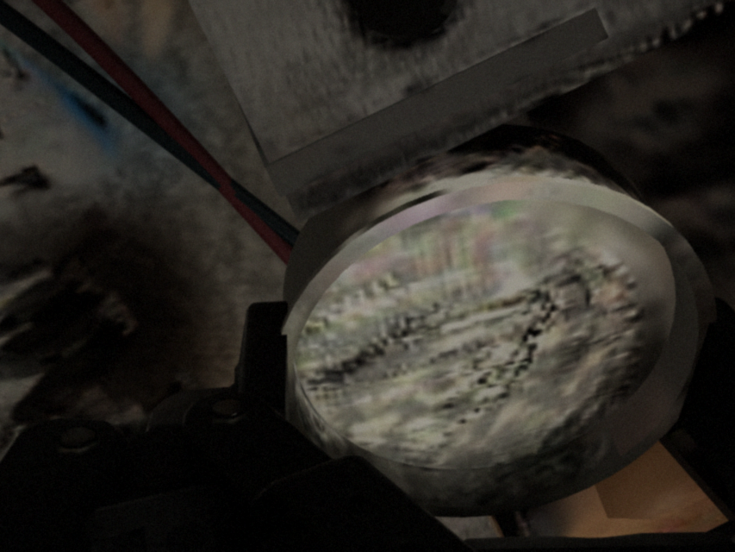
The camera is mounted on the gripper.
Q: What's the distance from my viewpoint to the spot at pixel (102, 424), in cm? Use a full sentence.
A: Measured from the camera, the spot at pixel (102, 424) is 11.4 centimeters away.
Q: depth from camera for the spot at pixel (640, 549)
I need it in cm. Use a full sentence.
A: The z-distance from the camera to the spot at pixel (640, 549) is 9.6 centimeters.
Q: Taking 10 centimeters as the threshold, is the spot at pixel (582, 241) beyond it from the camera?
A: yes
